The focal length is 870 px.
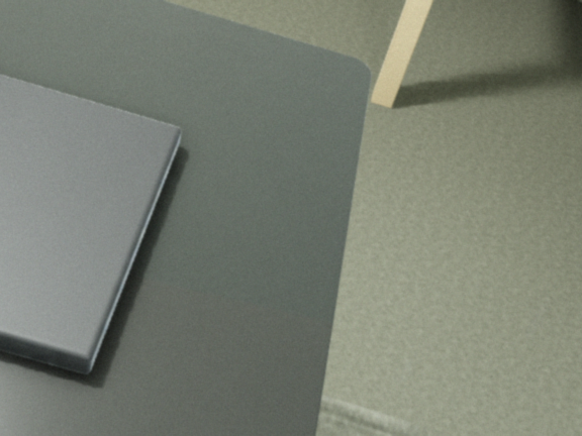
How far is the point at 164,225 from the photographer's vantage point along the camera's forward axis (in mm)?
692

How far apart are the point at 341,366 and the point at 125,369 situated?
3.164ft

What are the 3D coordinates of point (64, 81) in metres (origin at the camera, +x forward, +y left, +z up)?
(0.780, 0.205, 0.124)

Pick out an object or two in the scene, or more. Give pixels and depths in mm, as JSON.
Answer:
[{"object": "dark rectangular slab", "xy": [69, 180], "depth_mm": 670}]

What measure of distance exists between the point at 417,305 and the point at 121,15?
96.7 centimetres

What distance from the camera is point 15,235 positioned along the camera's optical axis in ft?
2.037

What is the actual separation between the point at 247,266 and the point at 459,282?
3.637 ft

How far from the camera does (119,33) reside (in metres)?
0.847

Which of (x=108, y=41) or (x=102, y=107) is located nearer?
(x=102, y=107)

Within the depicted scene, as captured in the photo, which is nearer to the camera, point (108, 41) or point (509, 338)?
point (108, 41)

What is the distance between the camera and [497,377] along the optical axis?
1584 millimetres

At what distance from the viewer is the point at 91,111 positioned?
72.9 cm

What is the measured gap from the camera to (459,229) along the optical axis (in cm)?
183.0

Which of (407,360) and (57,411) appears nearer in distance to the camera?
(57,411)

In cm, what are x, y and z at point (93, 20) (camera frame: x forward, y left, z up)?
(85.1, 19.5, 19.5)

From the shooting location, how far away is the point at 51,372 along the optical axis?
0.578 metres

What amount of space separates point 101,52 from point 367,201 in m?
1.070

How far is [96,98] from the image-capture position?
77.5cm
